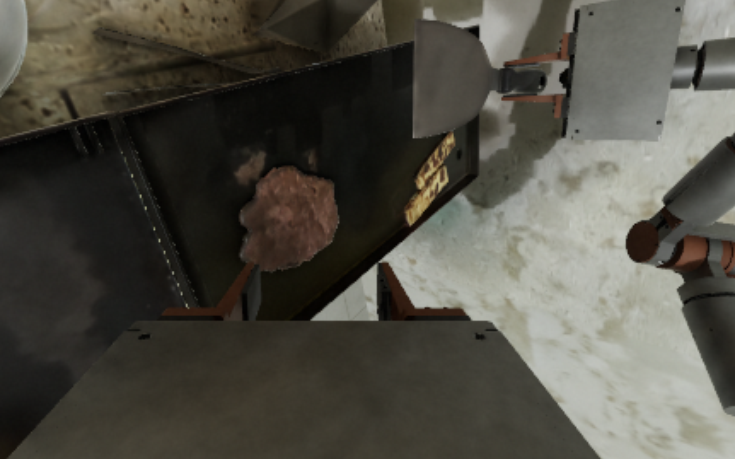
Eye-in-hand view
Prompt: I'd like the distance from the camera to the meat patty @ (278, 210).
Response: 36.5 cm

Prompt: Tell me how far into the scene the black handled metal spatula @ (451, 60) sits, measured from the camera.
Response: 37.5 cm

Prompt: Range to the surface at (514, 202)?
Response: 116.9 cm

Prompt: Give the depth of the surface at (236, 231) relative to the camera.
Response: 34.1 cm

